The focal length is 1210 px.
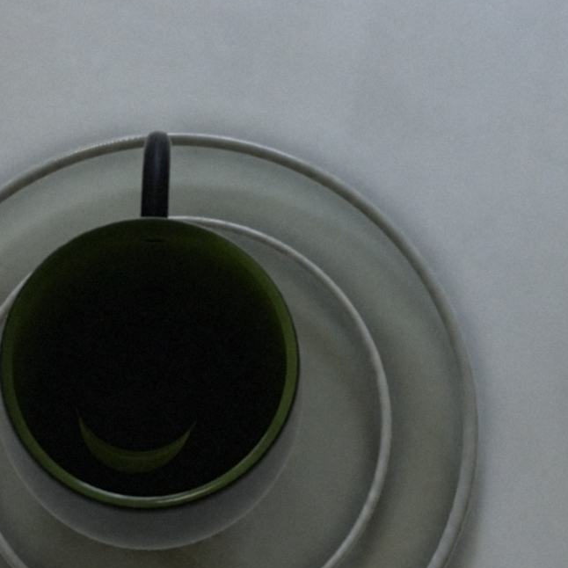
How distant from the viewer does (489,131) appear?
53.0 cm

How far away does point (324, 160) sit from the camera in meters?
0.519

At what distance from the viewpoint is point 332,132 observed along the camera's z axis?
1.716ft

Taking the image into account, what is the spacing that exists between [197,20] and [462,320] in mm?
174

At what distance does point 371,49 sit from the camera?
1.756 ft

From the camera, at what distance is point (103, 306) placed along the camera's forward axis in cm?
45.2

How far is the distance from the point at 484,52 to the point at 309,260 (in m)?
0.132

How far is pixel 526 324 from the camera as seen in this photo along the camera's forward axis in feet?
1.669

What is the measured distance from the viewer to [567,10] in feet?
1.805

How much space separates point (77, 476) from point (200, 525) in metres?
0.086

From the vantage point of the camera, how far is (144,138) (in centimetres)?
48.9

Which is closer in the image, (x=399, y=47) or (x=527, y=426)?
(x=527, y=426)

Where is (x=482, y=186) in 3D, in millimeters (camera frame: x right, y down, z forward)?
(86, -42, 523)

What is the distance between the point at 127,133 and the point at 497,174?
0.160m

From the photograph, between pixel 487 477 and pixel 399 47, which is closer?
pixel 487 477

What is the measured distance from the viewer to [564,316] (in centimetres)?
51.1

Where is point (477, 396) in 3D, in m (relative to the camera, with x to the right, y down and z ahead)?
(0.080, 0.047, 0.498)

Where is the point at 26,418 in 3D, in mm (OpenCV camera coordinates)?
(-92, 48, 435)

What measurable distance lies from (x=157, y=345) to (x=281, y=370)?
0.199 feet

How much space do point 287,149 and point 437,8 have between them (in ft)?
0.320
